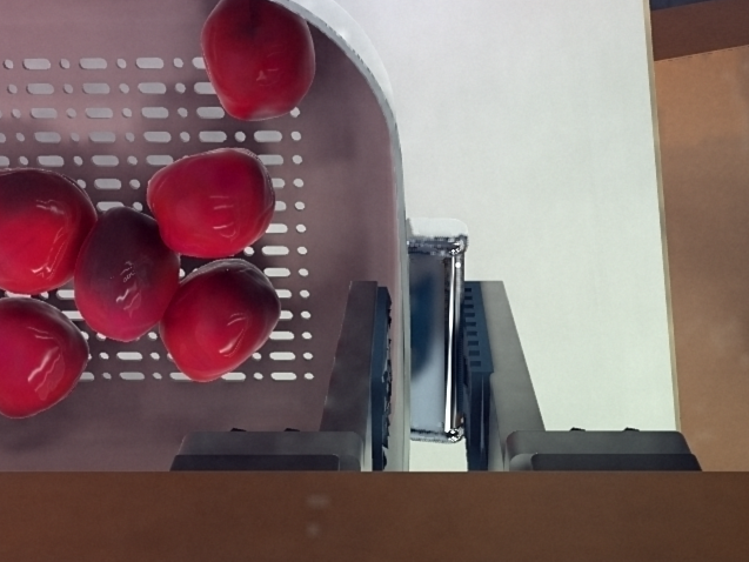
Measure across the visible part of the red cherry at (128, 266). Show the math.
True span ~ 3.1 cm
Edges: (96, 332), (153, 218)
Span in the image = sqrt((153 - 96)**2 + (332 - 218)**2) = 127 px
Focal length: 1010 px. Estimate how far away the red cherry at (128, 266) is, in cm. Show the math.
Depth = focal length * true span / span in the image = 1010 * 3.1 / 127 = 24.7 cm
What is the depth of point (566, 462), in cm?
14.0
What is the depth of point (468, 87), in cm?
31.5
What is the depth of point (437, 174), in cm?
32.5
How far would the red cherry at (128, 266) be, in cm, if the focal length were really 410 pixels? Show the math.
Depth = focal length * true span / span in the image = 410 * 3.1 / 127 = 10.0 cm
